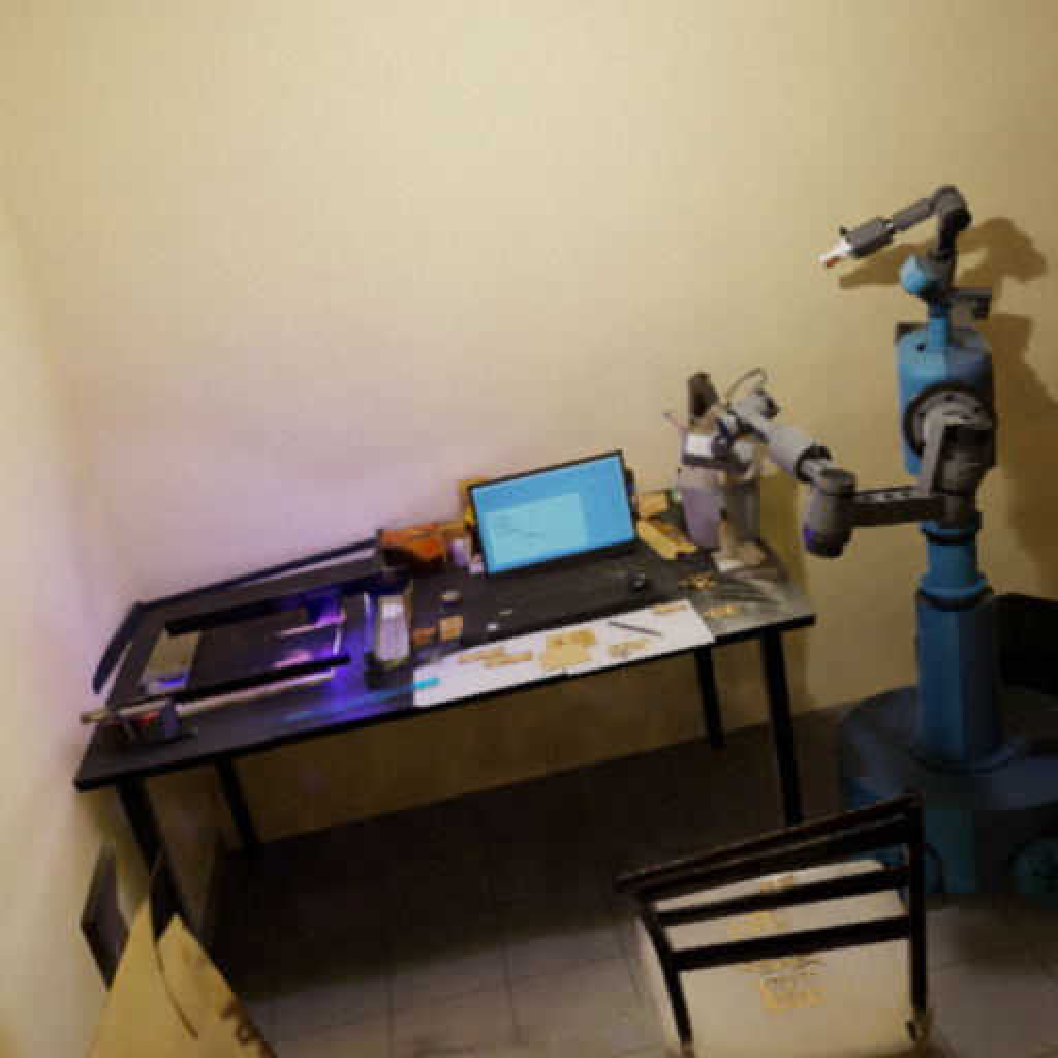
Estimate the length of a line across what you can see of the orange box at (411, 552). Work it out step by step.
Physical size ≈ 14.6 cm
Opposite edges: (384, 557), (444, 547)
Apparent size = sqrt((444 - 384)^2 + (557 - 547)^2) = 61 px
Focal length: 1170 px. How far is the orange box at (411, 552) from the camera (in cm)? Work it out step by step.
Depth = focal length * physical size / apparent size = 1170 * 14.6 / 61 = 280.0 cm
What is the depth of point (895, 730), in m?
2.739
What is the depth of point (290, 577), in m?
2.998
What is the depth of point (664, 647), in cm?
228.9
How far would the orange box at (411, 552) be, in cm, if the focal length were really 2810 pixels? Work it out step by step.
Depth = focal length * physical size / apparent size = 2810 * 14.6 / 61 = 672.6 cm
